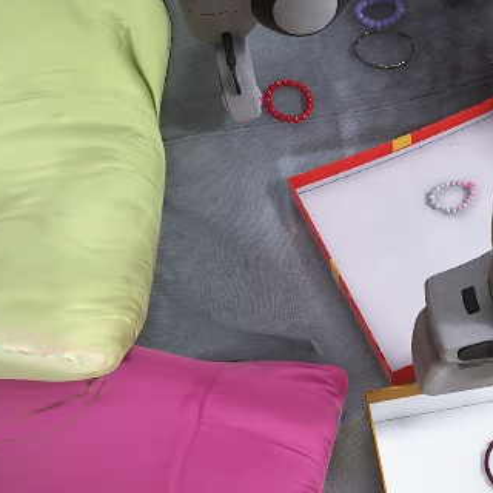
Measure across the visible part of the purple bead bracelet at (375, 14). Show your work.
Real size: about 5.6 cm
Endpoints: (354, 14), (400, 14)
Apparent size = 400 - 354 = 46 px
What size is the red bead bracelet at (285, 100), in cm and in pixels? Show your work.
Real size: about 6.1 cm
Endpoints: (265, 96), (314, 106)
Apparent size = sqrt((314 - 265)^2 + (106 - 96)^2) = 50 px
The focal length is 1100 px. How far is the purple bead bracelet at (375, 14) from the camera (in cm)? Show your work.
Distance from the camera = focal length * real size / apparent size = 1100 * 5.6 / 46 = 133.9 cm
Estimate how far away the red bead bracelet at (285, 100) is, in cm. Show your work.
Distance from the camera = focal length * real size / apparent size = 1100 * 6.1 / 50 = 134.2 cm
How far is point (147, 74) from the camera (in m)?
1.347
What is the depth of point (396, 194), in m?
1.208
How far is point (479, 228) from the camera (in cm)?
116.5
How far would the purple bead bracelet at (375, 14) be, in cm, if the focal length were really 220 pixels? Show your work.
Distance from the camera = focal length * real size / apparent size = 220 * 5.6 / 46 = 26.8 cm
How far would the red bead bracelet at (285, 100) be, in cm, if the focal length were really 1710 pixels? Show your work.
Distance from the camera = focal length * real size / apparent size = 1710 * 6.1 / 50 = 208.6 cm
